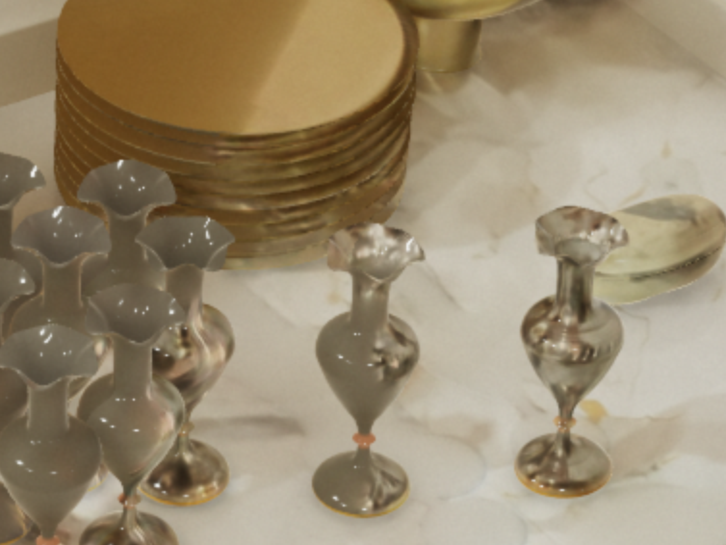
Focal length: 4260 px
Prompt: How far into the scene is pixel 60,476, counting from the camera, in feet? Format: JSON
Response: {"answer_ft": 11.1}

Prompt: distance the standing vase at 569,359 and pixel 280,141
Report lengths in feet. Format: JSON
Response: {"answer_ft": 1.3}

Prompt: At what distance from the camera does the standing vase at 569,359 appear, in feet? Format: JSON
Response: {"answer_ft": 11.6}

Prompt: So is pixel 297,6 further from the camera than 7.6 feet, would you say? Format: JSON
Response: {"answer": true}

Prompt: How far off is pixel 328,461 from whoever took this picture, in feet? Format: JSON
Response: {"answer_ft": 11.9}

Prompt: Say the depth of pixel 534,440. Report lengths in feet. Format: JSON
Response: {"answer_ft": 12.0}

Prompt: camera to pixel 280,141 distance pls
Report lengths in feet. Format: JSON
Response: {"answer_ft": 12.5}

Prompt: Give me the range from the camera to pixel 178,264. Report lengths in feet. Format: JSON
Response: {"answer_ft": 11.5}

